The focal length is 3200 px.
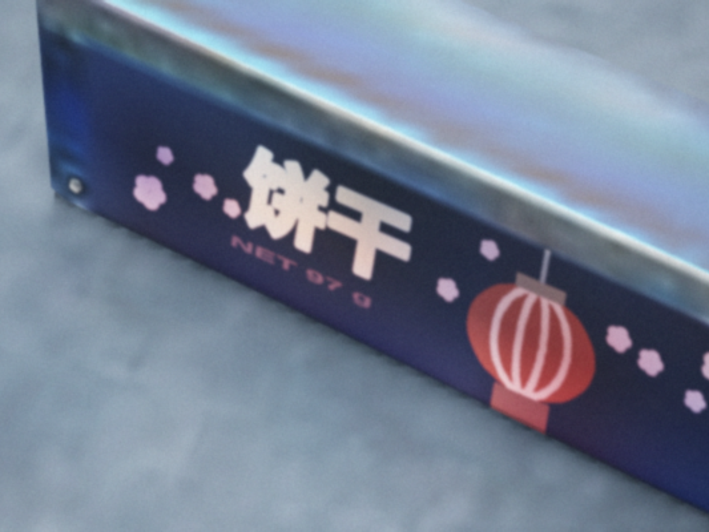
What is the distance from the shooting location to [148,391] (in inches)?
21.99

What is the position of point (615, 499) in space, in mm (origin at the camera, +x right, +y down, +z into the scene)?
(44, 40, 546)

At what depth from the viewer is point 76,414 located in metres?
0.554

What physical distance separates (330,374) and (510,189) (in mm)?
60

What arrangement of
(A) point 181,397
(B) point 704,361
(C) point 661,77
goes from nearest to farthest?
(B) point 704,361
(A) point 181,397
(C) point 661,77

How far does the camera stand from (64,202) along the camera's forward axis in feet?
1.937

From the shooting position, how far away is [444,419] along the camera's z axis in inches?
21.94

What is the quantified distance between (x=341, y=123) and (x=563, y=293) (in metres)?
0.047

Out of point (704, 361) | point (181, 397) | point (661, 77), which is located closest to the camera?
point (704, 361)

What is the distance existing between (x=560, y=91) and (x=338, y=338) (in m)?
0.065

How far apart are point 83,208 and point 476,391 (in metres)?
0.085

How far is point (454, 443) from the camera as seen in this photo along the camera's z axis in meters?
0.553

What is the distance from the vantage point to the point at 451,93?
535 millimetres

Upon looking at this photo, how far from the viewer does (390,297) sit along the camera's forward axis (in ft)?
1.821

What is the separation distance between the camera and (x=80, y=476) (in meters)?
0.544

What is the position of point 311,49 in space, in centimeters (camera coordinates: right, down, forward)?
(-0.7, -3.7, 54.2)

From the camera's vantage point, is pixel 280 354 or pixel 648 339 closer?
pixel 648 339

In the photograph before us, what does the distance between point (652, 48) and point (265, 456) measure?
132 millimetres

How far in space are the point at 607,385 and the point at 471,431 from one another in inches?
1.18

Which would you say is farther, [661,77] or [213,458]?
[661,77]

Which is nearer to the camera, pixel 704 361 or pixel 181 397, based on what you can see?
pixel 704 361

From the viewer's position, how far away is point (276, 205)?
55.7cm

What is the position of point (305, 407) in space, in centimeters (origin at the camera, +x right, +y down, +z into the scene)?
(-0.9, 2.5, 55.8)
